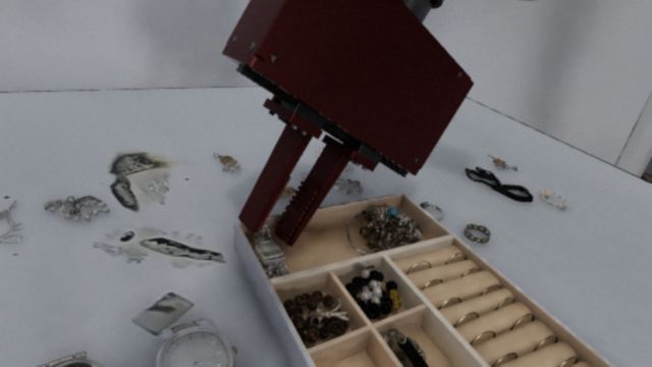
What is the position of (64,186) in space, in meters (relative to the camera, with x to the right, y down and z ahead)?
(-0.221, 0.002, 0.356)

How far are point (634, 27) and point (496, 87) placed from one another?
404 mm

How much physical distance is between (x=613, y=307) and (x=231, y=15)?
565 millimetres

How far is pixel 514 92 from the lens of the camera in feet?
3.060

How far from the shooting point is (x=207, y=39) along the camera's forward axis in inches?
23.89

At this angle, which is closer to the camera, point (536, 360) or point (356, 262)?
point (536, 360)

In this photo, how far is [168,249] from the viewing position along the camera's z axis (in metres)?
0.302

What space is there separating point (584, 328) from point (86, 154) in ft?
1.455

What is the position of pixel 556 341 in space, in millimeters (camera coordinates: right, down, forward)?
(137, 94, 250)

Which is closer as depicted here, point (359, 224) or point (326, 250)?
point (326, 250)

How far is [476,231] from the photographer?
37.1 centimetres

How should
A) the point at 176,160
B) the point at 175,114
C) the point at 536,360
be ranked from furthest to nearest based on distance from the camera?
the point at 175,114 → the point at 176,160 → the point at 536,360

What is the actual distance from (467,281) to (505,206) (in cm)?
17.0

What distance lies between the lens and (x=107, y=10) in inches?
21.09

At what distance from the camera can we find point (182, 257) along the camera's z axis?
0.971ft

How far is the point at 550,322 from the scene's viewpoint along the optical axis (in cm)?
25.4

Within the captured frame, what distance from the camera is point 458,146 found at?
0.545 metres

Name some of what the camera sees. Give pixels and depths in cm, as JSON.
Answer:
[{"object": "grey beaded jewellery", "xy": [51, 202], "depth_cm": 32.7}, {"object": "beaded jewelry", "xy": [373, 304], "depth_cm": 25.2}, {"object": "black hair tie", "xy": [515, 197], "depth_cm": 43.1}, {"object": "dark beaded bracelets", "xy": [311, 302], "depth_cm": 25.0}]
